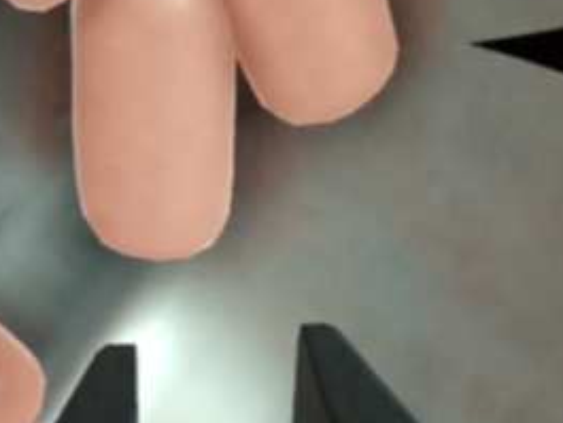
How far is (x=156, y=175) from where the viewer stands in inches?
6.86

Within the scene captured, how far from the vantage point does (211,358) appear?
20.1cm

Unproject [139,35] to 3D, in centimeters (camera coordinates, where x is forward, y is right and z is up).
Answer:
(16.7, -1.6, 1.9)

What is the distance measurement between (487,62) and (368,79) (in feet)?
0.053

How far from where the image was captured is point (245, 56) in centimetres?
17.5

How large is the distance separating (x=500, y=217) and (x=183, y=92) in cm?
4.3

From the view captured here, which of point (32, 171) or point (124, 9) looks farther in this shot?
point (32, 171)

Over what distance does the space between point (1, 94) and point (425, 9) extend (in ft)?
0.169

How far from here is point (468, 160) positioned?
18.7cm

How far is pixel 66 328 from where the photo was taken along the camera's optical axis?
0.202 metres

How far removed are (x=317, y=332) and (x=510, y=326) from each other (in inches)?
2.62

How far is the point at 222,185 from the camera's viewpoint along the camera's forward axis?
18.1 cm

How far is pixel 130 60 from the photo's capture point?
0.169m

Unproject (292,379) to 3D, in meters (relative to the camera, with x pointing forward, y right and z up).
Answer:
(0.198, 0.001, -0.022)

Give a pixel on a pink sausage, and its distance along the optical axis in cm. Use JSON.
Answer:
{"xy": [130, 124], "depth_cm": 17.2}

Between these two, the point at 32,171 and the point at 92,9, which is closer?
the point at 92,9

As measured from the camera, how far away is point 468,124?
0.185 metres
